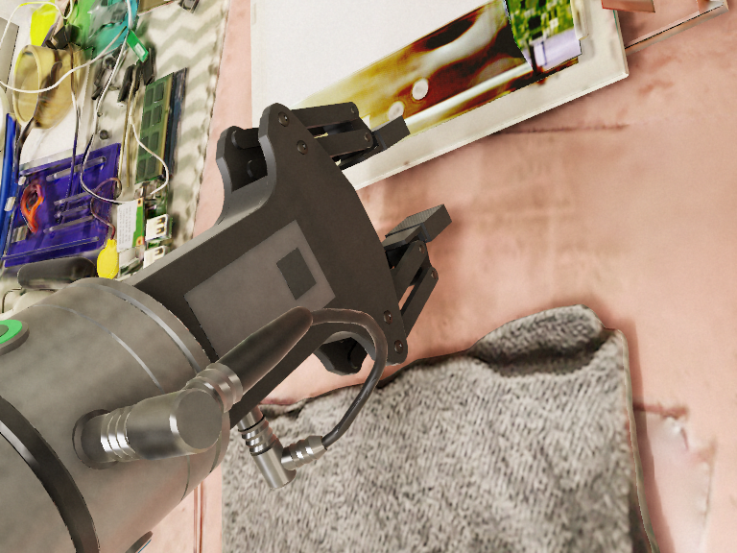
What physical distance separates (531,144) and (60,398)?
215 millimetres

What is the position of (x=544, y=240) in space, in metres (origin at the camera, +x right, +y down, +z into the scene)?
(0.066, -0.013, 0.295)

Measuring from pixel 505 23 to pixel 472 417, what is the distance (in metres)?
0.156

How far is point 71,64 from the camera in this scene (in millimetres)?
543

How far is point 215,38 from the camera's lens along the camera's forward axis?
18.27 inches

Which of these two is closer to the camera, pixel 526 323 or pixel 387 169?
pixel 526 323

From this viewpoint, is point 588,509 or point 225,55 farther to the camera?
point 225,55

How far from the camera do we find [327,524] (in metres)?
0.322

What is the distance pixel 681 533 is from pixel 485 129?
0.162m

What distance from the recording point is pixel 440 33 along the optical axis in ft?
1.108

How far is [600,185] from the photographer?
28.5 centimetres

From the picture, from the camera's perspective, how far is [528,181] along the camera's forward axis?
1.002 feet

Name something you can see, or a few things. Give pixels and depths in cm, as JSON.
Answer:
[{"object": "green ram module", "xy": [157, 105], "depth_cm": 47.9}, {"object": "wifi card", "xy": [131, 225], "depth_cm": 45.6}, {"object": "thin wire", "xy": [73, 38], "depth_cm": 56.5}]

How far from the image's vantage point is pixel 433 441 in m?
0.298

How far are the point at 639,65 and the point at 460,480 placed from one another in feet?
0.536

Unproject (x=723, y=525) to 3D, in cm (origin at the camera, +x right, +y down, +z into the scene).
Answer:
(10.6, 7.4, 23.5)

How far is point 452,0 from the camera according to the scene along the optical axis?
1.108 feet

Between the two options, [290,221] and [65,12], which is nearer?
[290,221]
